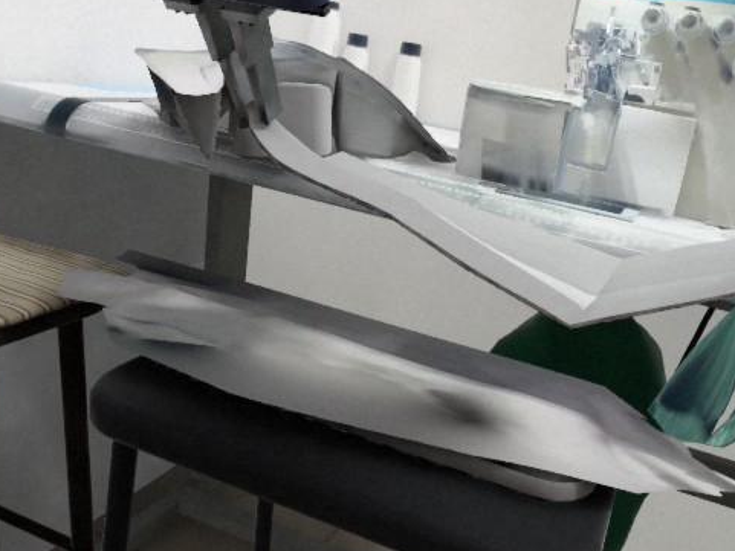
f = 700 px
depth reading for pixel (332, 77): 70.3 cm.
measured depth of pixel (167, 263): 79.5 cm.
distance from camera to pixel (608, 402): 58.5 cm.
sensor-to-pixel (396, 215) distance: 46.1 cm.
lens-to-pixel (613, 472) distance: 47.8 cm.
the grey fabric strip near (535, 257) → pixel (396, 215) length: 12.8 cm.
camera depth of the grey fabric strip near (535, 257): 52.4 cm.
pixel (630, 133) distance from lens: 66.4 cm.
